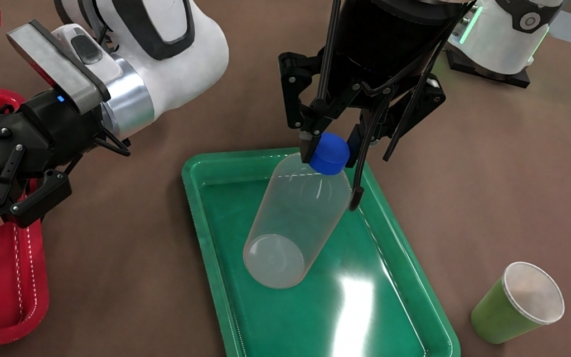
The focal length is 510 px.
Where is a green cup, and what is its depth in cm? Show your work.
Position in the image: (494, 317)
Edge pixels: (471, 316), (556, 284)
Size in pixels = √((556 - 471)² + (316 - 284)²) = 91 px
Real size ≈ 10.5 cm
Depth = focal length · real size / size in pixels = 510 · 10.5 / 91 = 58.8 cm
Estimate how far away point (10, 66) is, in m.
0.700
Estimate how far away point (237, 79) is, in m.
0.808
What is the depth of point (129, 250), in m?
0.573
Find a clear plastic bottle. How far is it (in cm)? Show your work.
Position in the image: (292, 221)
Edge pixels: (258, 209), (328, 237)
Size in pixels = √((328 - 258)² + (237 - 209)²) = 75 px
Real size ≈ 7.7 cm
Depth = focal length · real size / size in pixels = 510 · 7.7 / 75 = 52.4 cm
